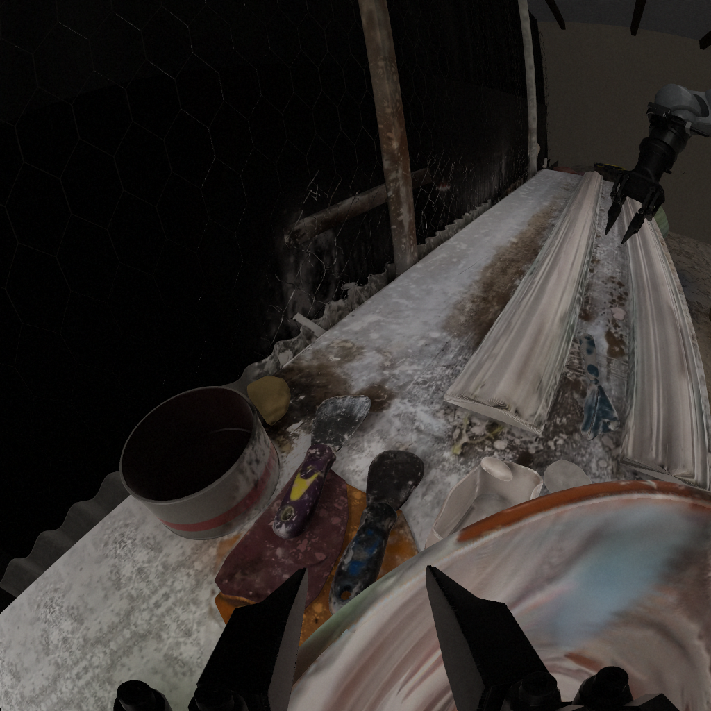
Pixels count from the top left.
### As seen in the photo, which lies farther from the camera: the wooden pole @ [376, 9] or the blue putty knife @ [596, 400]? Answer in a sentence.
It would be the wooden pole.

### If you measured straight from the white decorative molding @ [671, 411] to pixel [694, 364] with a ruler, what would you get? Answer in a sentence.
My estimate is 0.163 metres.

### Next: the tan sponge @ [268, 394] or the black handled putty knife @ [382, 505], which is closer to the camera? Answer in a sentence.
The black handled putty knife is closest.

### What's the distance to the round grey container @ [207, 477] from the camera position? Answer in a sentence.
The depth is 0.402 metres.

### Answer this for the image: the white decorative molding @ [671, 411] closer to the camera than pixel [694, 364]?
yes

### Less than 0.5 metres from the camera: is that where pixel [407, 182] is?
no

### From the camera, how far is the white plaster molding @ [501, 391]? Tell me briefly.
Somewhere near 0.396 metres.

